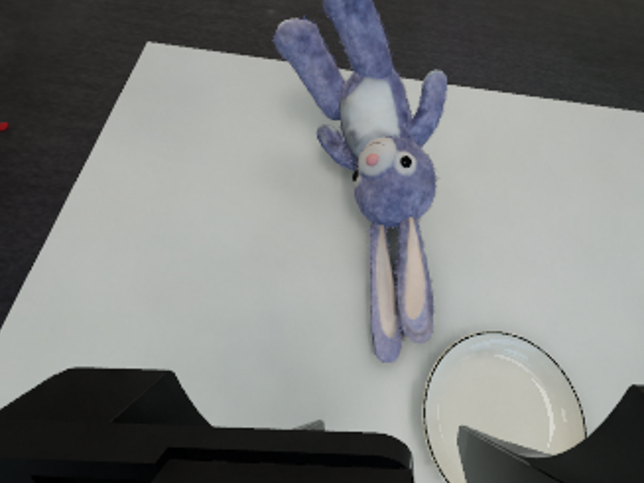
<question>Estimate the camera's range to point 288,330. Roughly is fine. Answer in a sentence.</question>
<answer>From the lens, point 288,330 is about 35 centimeters away.</answer>
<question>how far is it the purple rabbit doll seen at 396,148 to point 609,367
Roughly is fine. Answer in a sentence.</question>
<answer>From the purple rabbit doll seen at 396,148 to point 609,367 it is 39 centimeters.</answer>
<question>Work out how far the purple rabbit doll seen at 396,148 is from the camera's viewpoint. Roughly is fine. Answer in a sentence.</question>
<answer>The camera's distance to the purple rabbit doll seen at 396,148 comes out to 34 centimeters.</answer>
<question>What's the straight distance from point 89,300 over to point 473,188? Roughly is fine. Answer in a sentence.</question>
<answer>Taking depth into account, point 89,300 and point 473,188 are 53 centimeters apart.</answer>
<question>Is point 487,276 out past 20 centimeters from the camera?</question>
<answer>Yes.</answer>
